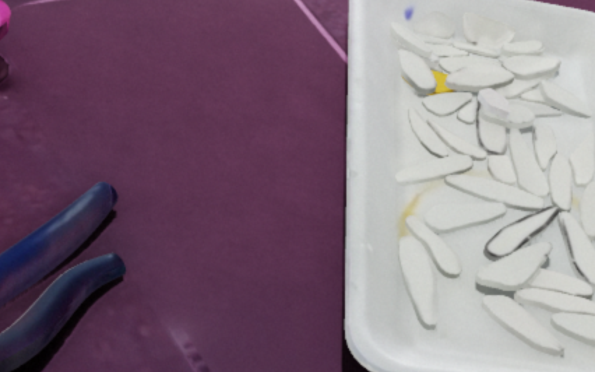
Compute the depth of the navy handled nippers near <9, 351> in camera coordinates. I need it in centimeters.
49.3
Which is farther away in this picture, the white foam tray near <376, 230> or the spot at <460, 67>?
spot at <460, 67>
Using depth, how far is the navy handled nippers near <9, 351> from the petal near <574, 234>? I need it in centimeters.
26.9
